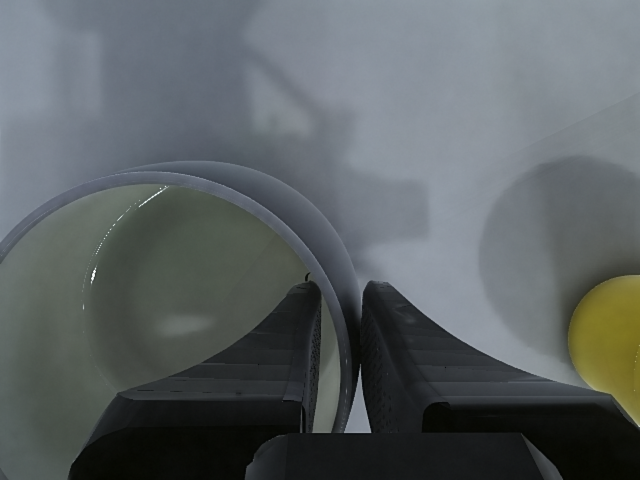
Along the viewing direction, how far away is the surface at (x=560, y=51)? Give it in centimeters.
19.9cm
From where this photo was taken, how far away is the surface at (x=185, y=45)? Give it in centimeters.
19.8cm
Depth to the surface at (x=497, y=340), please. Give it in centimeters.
20.2cm
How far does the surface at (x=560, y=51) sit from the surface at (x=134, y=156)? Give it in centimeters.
16.7cm
